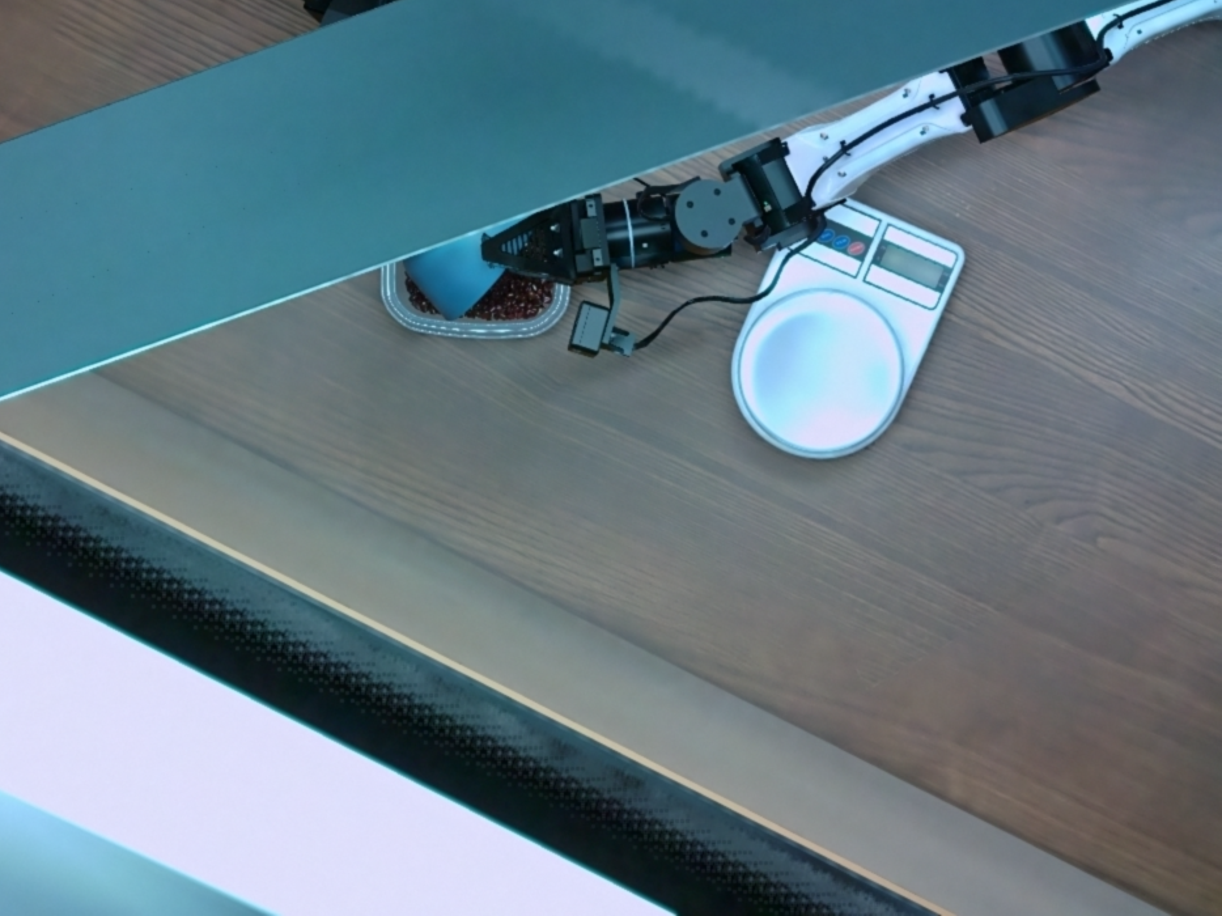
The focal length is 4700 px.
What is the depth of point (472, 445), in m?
4.148
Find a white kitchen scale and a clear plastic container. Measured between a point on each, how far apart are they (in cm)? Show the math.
White kitchen scale: pixel (830, 394), depth ≈ 407.5 cm
Clear plastic container: pixel (478, 329), depth ≈ 407.1 cm
Offset in the image plane ≈ 31.0 cm
Depth offset = 407.5 - 407.1 = 0.4 cm
Straight-line distance = √(offset in the image plane² + depth offset²) = √(31.0² + 0.4²) = 31.0 cm
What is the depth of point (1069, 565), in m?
4.092
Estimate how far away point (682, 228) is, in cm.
381.1
